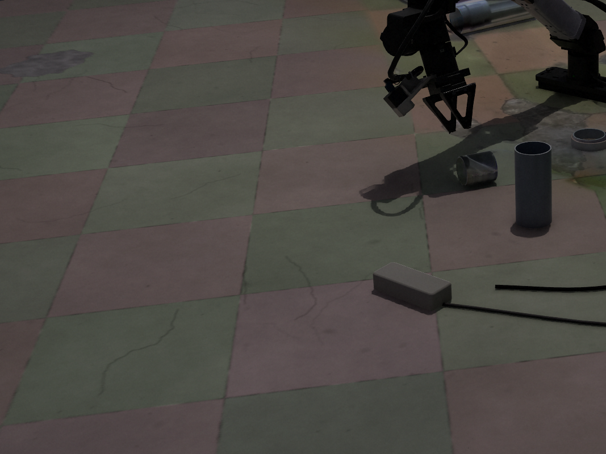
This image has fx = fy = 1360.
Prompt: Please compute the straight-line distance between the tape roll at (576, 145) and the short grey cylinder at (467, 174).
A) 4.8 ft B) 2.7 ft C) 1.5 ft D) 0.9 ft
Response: D)

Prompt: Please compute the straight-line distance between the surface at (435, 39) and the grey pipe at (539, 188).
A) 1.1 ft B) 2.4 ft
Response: A)

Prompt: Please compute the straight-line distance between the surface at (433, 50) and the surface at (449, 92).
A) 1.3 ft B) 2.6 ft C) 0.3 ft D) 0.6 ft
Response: C)

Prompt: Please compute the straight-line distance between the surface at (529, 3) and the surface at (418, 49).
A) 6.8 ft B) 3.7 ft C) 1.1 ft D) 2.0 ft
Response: C)

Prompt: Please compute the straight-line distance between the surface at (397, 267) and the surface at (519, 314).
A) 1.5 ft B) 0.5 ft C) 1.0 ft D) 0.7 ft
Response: D)

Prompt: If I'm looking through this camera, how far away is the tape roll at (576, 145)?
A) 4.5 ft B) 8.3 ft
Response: B)

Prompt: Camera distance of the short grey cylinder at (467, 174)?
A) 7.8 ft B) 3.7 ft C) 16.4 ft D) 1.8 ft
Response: A)

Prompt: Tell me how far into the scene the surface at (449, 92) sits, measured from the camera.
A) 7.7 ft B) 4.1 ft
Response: A)

